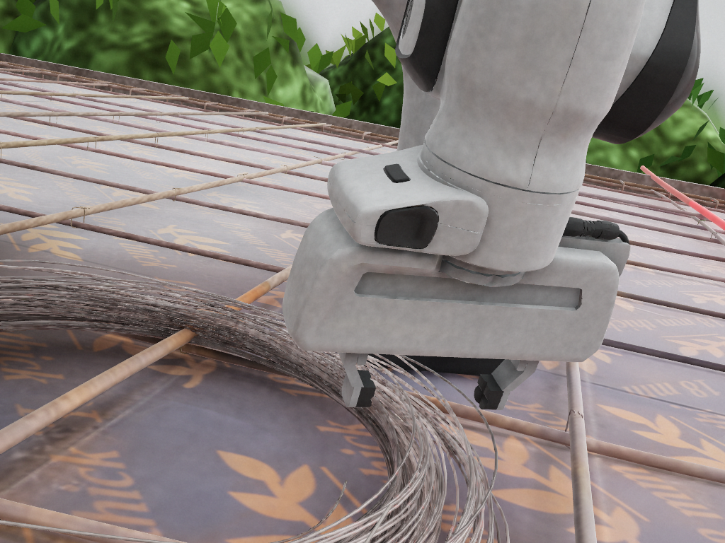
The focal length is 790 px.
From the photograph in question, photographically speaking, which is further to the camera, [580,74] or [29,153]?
[29,153]

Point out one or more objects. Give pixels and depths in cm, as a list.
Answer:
- orange-red pipe [713,215]: 203.2 cm
- wire coil [78,300]: 58.5 cm

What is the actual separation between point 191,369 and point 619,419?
1.172 feet

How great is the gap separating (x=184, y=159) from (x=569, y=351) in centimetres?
139.0

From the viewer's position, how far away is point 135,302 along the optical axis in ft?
2.020

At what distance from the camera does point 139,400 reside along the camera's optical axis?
0.547m

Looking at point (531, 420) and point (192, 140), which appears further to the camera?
point (192, 140)

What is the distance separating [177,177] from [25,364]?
940 millimetres

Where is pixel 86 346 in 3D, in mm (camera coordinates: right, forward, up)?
(-218, 621, -59)

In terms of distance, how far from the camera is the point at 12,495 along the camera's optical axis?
0.413m

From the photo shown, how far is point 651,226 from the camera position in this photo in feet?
6.133

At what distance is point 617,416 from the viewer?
67.1 cm

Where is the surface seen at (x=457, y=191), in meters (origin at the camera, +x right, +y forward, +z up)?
(0.048, 0.396, 0.040)

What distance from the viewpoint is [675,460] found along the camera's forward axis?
57.6 cm

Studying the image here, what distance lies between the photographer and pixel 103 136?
157.0cm

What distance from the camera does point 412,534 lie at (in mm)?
399

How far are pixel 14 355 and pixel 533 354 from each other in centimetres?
37.5
